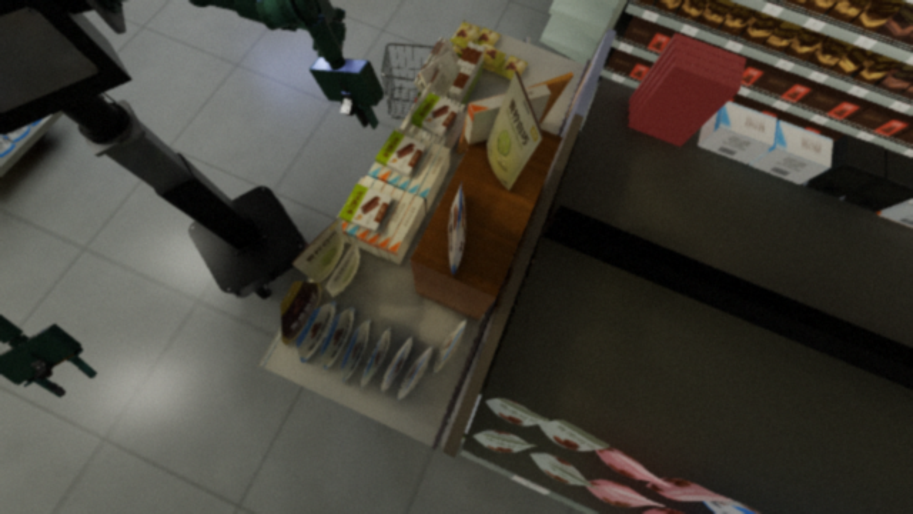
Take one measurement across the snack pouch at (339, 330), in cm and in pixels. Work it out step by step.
Actual size ≈ 14.6 cm
Opposite edges: (322, 365), (351, 307)
Size in pixels = √((351 − 322)² + (365 − 307)²) = 65 px
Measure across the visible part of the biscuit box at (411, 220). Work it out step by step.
Actual size ≈ 18.5 cm
Opposite edges: (391, 261), (423, 198)
Size in pixels = √((423 − 391)² + (261 − 198)²) = 71 px
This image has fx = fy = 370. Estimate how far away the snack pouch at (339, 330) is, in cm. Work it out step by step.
Depth = focal length × actual size ÷ size in pixels = 370 × 14.6 ÷ 65 = 83.1 cm
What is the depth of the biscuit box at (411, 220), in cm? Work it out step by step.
Depth = focal length × actual size ÷ size in pixels = 370 × 18.5 ÷ 71 = 96.4 cm
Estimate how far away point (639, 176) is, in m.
1.147
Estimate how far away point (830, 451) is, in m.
0.923
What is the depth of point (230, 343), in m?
2.126
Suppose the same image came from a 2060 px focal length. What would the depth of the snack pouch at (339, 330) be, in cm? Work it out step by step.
Depth = focal length × actual size ÷ size in pixels = 2060 × 14.6 ÷ 65 = 462.7 cm
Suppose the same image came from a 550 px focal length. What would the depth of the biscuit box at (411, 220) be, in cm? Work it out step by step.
Depth = focal length × actual size ÷ size in pixels = 550 × 18.5 ÷ 71 = 143.3 cm
